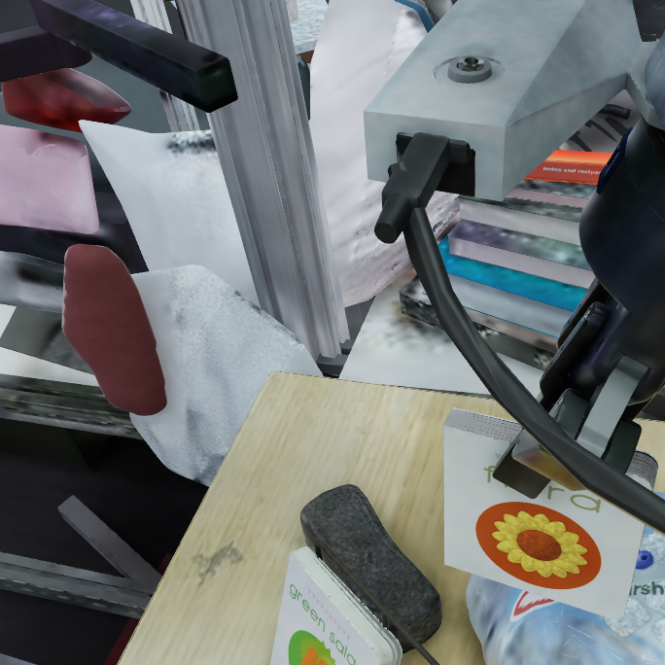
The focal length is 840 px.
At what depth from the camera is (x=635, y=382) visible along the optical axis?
0.889 ft

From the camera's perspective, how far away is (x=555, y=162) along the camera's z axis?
771mm

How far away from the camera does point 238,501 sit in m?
0.666

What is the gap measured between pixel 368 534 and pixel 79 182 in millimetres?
551

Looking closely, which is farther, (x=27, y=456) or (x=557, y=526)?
(x=27, y=456)

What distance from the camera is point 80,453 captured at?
170.9cm

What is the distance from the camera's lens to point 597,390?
0.277 metres

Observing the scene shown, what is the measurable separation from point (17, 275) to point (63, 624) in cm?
75.8

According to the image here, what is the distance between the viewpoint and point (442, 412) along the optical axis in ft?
2.307

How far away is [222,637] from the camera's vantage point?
57.9cm

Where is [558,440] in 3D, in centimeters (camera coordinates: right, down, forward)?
(4.1, 2.0, 15.5)

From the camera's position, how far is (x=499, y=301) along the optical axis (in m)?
0.796

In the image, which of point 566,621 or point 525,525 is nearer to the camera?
point 525,525

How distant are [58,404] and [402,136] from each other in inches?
38.74

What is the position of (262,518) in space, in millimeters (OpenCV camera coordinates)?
(-55, 145, 650)

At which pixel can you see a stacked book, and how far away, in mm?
(569, 260), 764 mm

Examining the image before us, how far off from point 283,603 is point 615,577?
21.8 centimetres

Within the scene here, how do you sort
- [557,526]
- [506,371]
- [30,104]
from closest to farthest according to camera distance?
[506,371], [557,526], [30,104]
